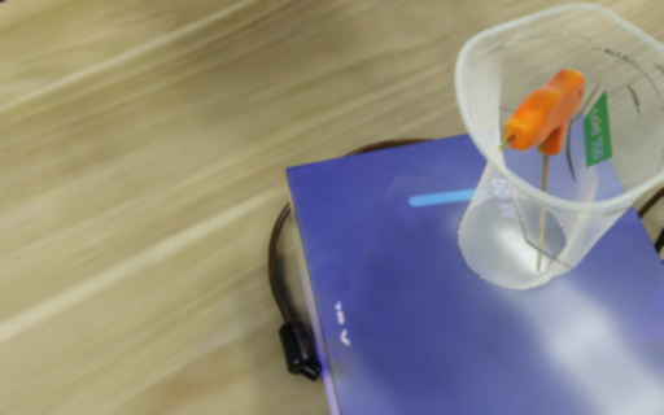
Less than 0.3 metres from the camera: is that where the black cable at (293, 350) is? Write 1 for yes and 0 for no.
0

How far is the black cable at (293, 350) to the point at (391, 199) (m)? Tell me briefly.
Roughly 0.102 metres in a straight line.

farther from camera: the point at (278, 218) than the point at (579, 397)? Write 1 for yes and 0 for no.
1

Under 0.8 metres from the camera, the point at (628, 237)? Write 1 for yes and 0 for no.
1

Kindly provide the distance between the point at (579, 397) and the point at (468, 177). In m, please. Tell me briefly.
Approximately 0.125 metres.

